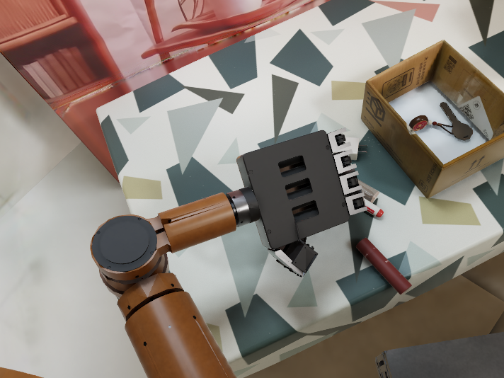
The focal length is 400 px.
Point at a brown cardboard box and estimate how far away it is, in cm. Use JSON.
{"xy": [480, 97], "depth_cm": 64.3}
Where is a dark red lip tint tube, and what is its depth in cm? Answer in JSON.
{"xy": [398, 282], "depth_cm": 59.6}
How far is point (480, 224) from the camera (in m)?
0.635
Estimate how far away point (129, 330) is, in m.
0.451
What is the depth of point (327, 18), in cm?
86.9
